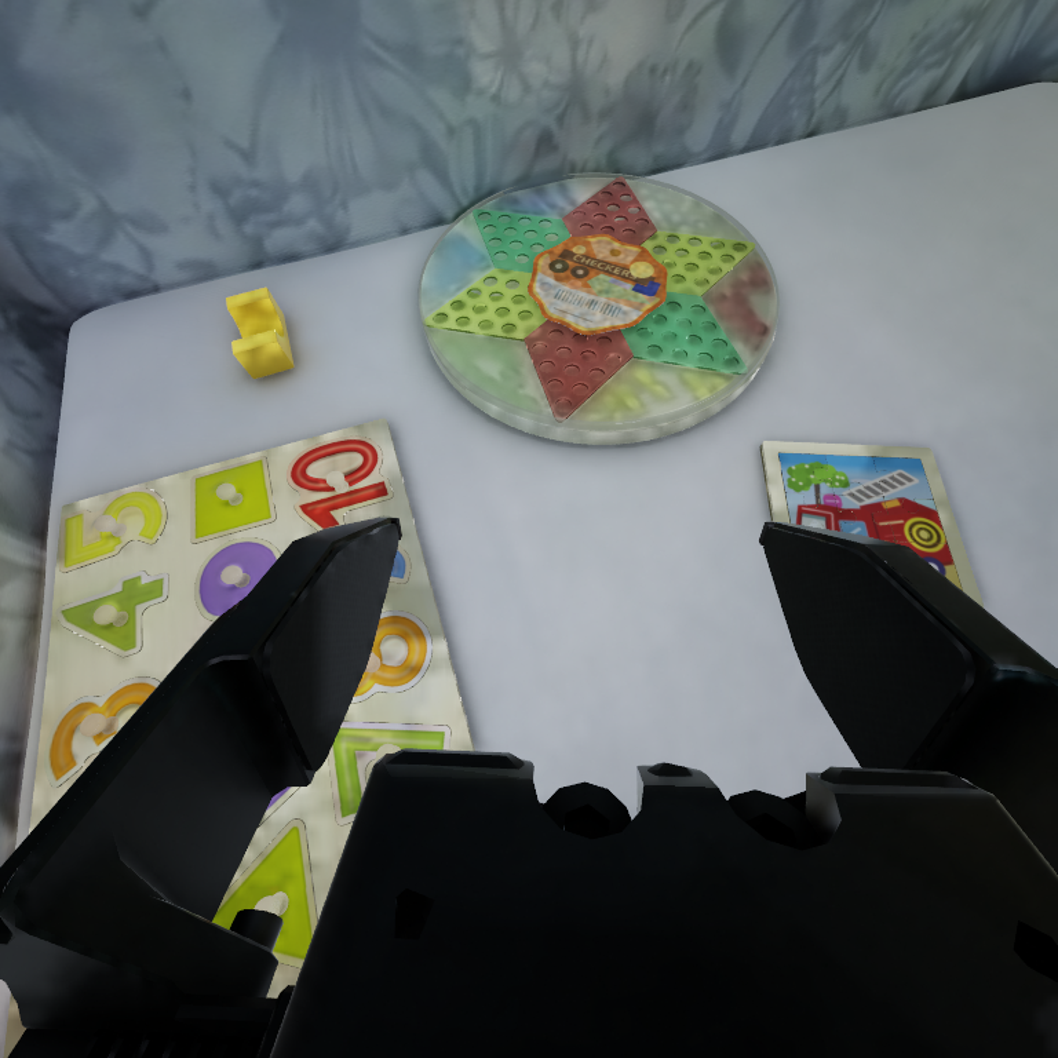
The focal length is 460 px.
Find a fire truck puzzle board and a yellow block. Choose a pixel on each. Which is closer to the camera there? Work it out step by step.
Fire truck puzzle board: at (940, 500), depth ≈ 28.7 cm
Yellow block: at (259, 356), depth ≈ 33.5 cm
Comparison: 28.7 < 33.5
Answer: fire truck puzzle board
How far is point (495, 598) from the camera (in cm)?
27.5
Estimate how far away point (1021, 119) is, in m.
0.459
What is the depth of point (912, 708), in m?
0.061
